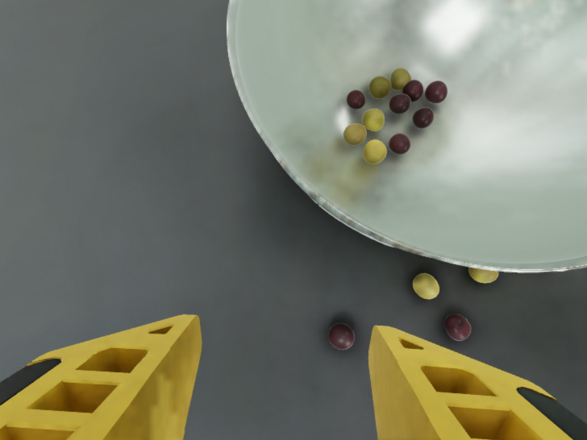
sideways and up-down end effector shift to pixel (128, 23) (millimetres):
135 to the left and 102 up
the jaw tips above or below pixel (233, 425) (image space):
above
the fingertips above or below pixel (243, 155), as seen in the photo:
below
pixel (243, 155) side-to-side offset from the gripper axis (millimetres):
35 to the left
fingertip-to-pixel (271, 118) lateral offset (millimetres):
12 to the left
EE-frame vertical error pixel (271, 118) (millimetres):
45 up
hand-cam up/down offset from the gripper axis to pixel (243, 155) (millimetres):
14 up
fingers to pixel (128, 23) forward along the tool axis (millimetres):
210
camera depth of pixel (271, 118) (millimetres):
167
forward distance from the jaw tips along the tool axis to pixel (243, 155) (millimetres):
142
